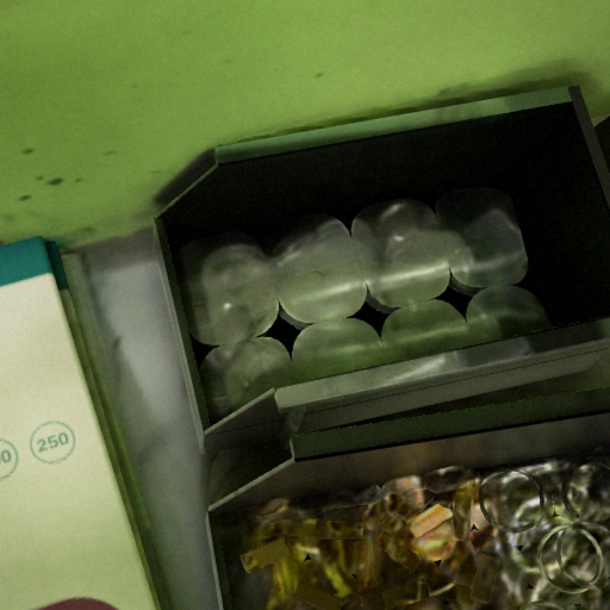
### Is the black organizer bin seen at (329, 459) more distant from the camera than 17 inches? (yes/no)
Yes.

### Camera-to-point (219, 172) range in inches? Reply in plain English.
It's about 23.5 inches away.

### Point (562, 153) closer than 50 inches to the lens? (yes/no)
Yes.

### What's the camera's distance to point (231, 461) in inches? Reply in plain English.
Maybe 25.2 inches.

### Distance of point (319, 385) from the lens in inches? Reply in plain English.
22.1 inches.

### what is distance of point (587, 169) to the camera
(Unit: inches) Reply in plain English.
Approximately 24.4 inches.

